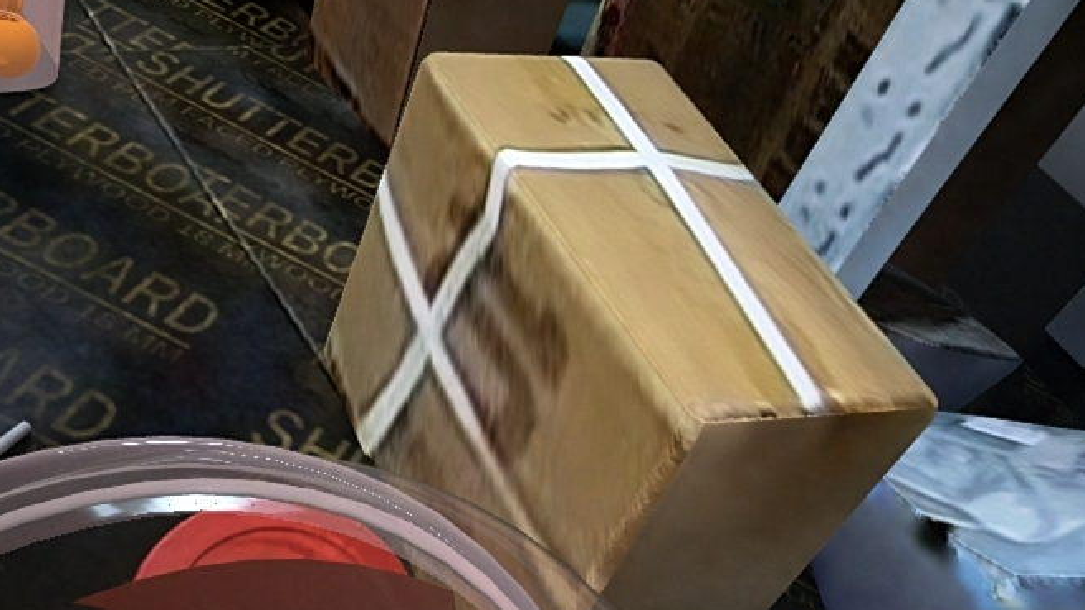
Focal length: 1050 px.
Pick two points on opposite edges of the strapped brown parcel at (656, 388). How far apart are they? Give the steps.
Actual span ≈ 27.1 cm
Endpoints: (390, 157), (828, 538)
Apparent span = √((828 − 390)² + (538 − 157)²) = 581 px
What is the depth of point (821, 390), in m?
0.403
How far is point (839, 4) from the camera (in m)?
0.582
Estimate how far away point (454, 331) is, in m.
0.484
